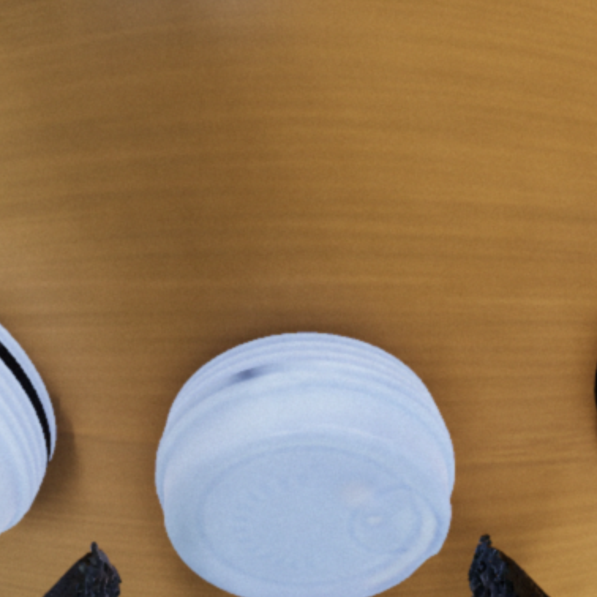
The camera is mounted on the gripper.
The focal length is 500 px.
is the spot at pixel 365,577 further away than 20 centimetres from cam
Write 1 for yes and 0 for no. 0
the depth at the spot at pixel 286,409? 10.3 centimetres.
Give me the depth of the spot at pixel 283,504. 11.2 centimetres.
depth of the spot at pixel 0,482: 10.7 centimetres.
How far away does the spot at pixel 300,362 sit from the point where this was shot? 11.1 centimetres.
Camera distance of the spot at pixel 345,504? 11.2 centimetres.
